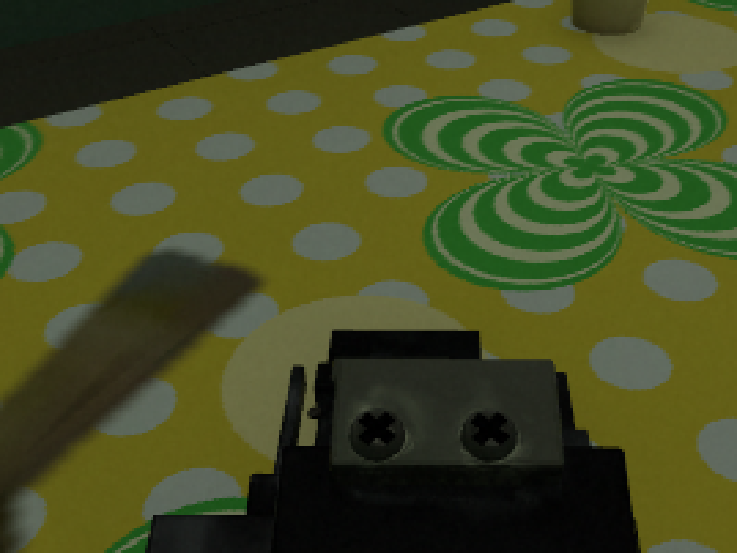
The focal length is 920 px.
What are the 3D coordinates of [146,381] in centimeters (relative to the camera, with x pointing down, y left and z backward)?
(3.3, 6.8, -28.7)

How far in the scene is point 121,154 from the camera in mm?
410

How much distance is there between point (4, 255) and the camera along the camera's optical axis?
0.348 meters

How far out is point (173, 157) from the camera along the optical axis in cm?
40.6

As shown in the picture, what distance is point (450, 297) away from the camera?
0.316 meters

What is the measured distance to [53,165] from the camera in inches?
15.90

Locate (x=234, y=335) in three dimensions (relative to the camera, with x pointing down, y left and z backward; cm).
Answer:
(2.0, 4.4, -30.4)

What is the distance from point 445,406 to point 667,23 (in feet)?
1.570

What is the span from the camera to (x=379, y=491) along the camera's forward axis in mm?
95

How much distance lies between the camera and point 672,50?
1.596ft

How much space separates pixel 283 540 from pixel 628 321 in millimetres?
230

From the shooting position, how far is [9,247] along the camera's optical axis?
352 mm

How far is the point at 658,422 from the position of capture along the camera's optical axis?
0.860 feet

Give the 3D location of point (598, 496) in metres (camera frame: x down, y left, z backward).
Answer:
(0.023, -0.024, -0.093)
